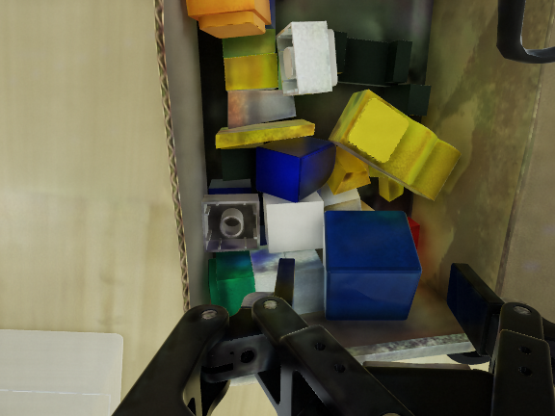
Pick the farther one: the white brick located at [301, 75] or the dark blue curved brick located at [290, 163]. It would be the dark blue curved brick.
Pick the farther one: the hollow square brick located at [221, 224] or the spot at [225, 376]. It would be the hollow square brick located at [221, 224].
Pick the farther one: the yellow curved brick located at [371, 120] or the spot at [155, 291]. It would be the spot at [155, 291].
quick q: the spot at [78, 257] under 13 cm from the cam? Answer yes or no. no
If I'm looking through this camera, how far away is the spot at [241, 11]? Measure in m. Roughly 0.158 m from the viewpoint.
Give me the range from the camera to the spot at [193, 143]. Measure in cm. Its depth is about 19.1 cm.
